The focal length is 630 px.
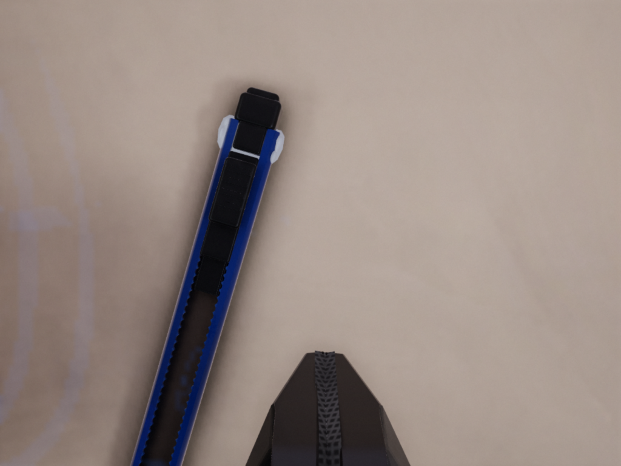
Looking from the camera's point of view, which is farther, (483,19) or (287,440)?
(483,19)

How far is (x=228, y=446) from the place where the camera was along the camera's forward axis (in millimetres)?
169

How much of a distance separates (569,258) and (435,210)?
38 mm

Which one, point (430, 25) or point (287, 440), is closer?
point (287, 440)

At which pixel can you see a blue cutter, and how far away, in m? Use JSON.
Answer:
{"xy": [224, 251], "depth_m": 0.161}

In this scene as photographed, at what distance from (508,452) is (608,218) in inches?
2.71

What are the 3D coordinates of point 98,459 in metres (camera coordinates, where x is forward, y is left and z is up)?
(0.169, 0.057, -0.061)

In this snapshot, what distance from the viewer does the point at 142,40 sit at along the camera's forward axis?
172 mm

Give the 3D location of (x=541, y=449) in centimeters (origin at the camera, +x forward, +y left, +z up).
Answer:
(16.9, -6.2, -5.8)

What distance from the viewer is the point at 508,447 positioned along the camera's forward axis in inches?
6.65

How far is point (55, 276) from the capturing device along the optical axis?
6.72 inches

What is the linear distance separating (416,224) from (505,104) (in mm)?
41

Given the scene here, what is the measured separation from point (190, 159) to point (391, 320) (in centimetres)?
7.0

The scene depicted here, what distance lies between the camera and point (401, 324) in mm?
170

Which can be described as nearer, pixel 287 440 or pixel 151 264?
pixel 287 440

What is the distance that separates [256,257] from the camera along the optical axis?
171mm

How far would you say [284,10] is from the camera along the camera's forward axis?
172 millimetres

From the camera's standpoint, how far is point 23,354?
170 mm
